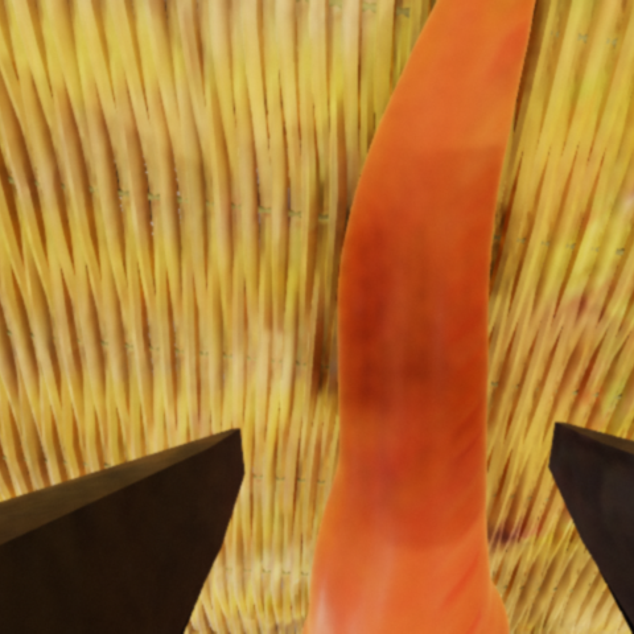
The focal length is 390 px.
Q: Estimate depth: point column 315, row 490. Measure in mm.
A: About 107 millimeters.
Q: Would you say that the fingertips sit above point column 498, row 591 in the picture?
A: Yes.
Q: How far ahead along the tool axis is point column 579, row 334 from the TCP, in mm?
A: About 18 millimeters.
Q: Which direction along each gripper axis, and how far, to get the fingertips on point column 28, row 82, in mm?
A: Left: 68 millimeters / up: 66 millimeters / forward: 12 millimeters.
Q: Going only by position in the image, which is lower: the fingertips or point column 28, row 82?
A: The fingertips.
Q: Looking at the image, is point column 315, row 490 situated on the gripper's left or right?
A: Left.
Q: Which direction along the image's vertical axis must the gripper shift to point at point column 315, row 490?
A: Down.
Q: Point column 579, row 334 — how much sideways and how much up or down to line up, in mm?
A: Right: 43 millimeters / up: 16 millimeters.
